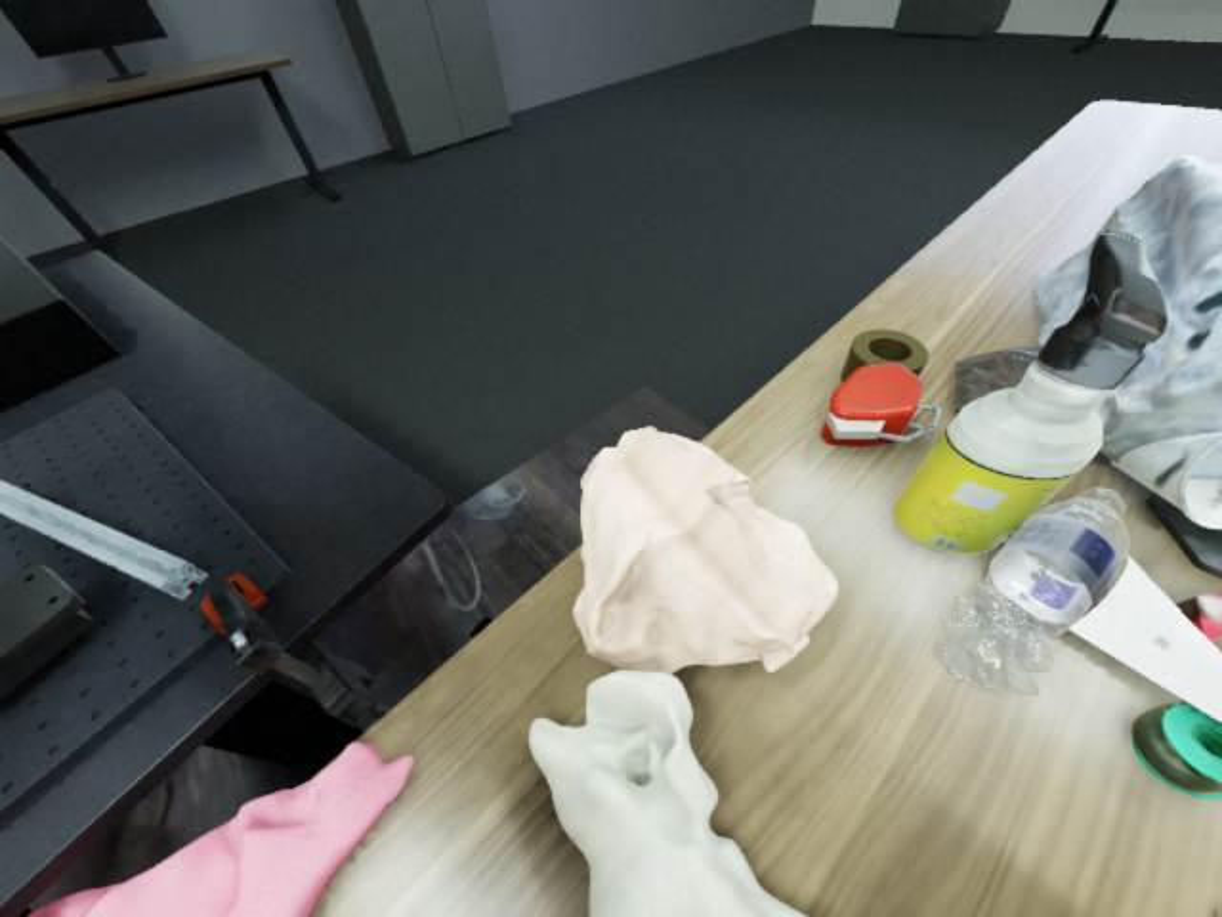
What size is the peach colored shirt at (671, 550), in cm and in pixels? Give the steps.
Physical size ~ 17.2 cm
Edge pixels: (582, 545), (821, 559)
Apparent size = sqrt((821 - 582)**2 + (559 - 545)**2) = 239 px
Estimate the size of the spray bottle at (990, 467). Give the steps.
Physical size ~ 17.4 cm
Edge pixels: (910, 539), (1082, 386)
Apparent size = sqrt((1082 - 910)**2 + (539 - 386)**2) = 230 px
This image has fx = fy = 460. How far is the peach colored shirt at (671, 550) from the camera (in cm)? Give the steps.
Distance = focal length * physical size / apparent size = 460 * 17.2 / 239 = 33.1 cm
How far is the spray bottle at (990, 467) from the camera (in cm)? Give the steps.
Distance = focal length * physical size / apparent size = 460 * 17.4 / 230 = 34.8 cm
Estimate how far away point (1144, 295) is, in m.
0.244
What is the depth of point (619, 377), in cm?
168.6
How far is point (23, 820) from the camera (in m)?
0.297
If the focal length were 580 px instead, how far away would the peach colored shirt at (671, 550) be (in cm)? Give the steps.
Distance = focal length * physical size / apparent size = 580 * 17.2 / 239 = 41.7 cm
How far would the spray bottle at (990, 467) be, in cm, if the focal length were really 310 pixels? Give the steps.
Distance = focal length * physical size / apparent size = 310 * 17.4 / 230 = 23.5 cm
